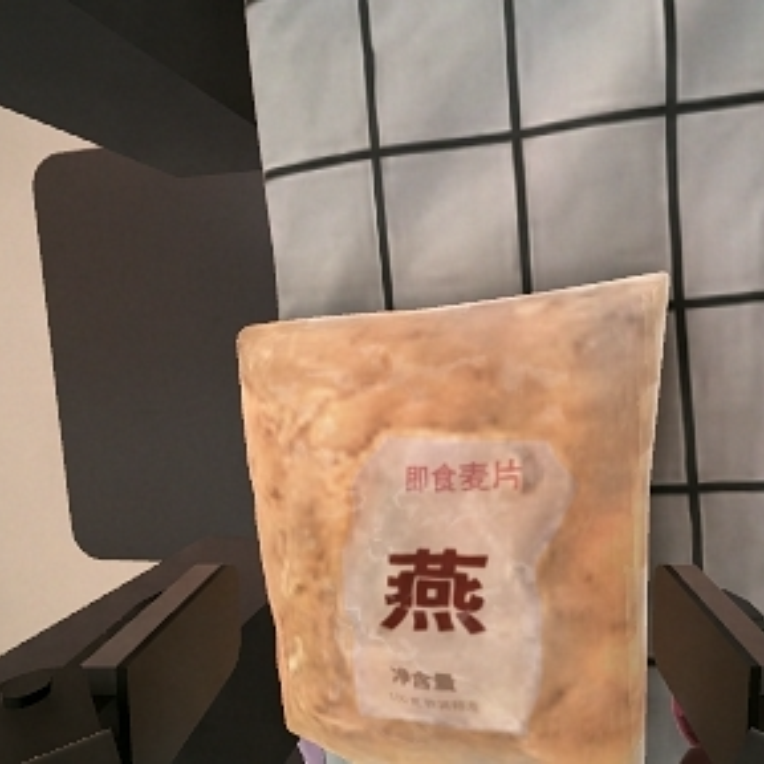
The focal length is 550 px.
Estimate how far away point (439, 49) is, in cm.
14.5
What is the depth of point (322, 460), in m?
0.13
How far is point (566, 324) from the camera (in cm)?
12.7
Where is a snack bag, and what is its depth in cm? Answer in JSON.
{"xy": [415, 592], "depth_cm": 12.9}
